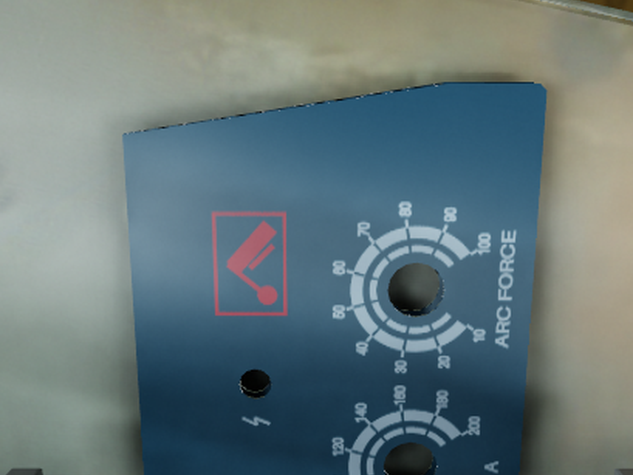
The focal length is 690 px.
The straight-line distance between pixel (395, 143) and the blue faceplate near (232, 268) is 31 millimetres.
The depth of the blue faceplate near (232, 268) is 106 millimetres.
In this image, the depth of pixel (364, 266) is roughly 106 millimetres.
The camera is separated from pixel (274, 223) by 105 millimetres.
